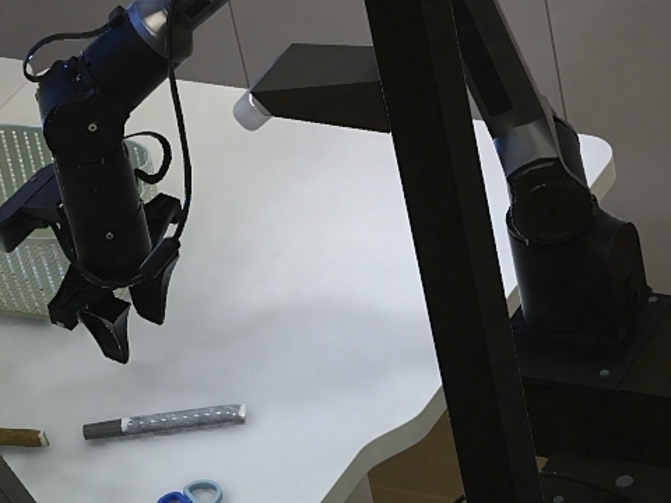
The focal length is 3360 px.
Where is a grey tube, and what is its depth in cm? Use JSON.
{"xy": [231, 412], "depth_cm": 263.3}
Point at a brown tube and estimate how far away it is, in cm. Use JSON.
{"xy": [34, 439], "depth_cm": 264.9}
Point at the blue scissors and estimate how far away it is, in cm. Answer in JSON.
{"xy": [204, 484], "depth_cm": 257.4}
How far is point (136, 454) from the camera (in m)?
2.629
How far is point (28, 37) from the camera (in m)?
3.994
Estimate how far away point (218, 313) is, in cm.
276.9
